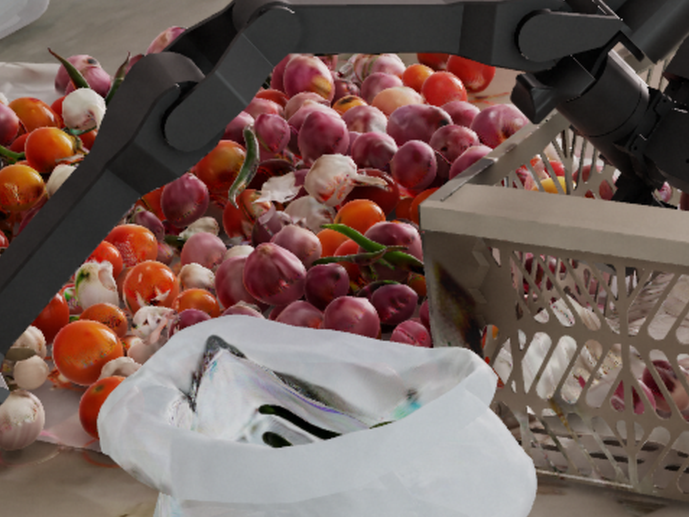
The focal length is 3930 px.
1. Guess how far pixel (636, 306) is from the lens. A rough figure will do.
3.0 metres
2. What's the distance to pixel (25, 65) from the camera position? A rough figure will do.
3.5 metres
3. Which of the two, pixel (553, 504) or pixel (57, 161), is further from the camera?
pixel (57, 161)
